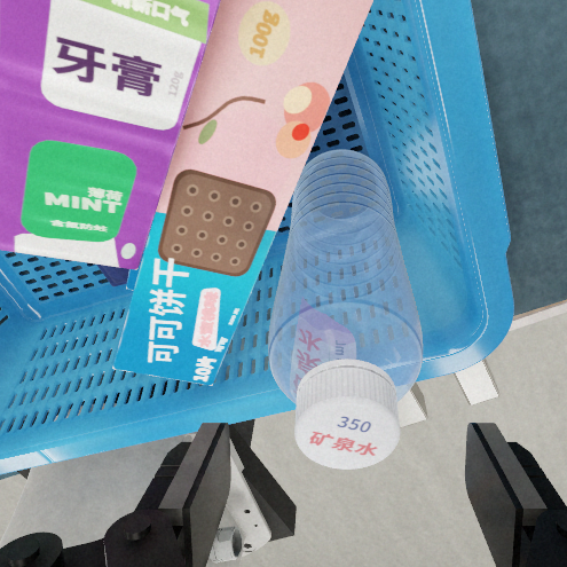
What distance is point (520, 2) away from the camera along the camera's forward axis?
0.24 m

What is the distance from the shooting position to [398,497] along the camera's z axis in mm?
1742

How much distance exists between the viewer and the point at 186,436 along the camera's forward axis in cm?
40.6

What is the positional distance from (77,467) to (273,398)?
0.617ft

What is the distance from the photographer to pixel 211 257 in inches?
8.74

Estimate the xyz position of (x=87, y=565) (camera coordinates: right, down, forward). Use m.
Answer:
(-0.036, 0.052, 0.104)

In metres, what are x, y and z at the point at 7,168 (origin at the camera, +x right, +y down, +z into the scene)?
(-0.094, -0.041, 0.182)

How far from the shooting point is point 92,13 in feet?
0.47

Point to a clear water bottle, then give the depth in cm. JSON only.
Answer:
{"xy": [348, 274], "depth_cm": 17.6}

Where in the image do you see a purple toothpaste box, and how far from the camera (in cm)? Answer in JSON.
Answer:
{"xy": [94, 73], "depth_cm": 15.7}

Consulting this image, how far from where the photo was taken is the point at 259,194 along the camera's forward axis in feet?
0.67

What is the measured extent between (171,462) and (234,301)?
0.11 meters

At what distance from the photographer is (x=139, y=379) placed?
305 mm

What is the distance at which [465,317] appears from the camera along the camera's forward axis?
0.24 metres
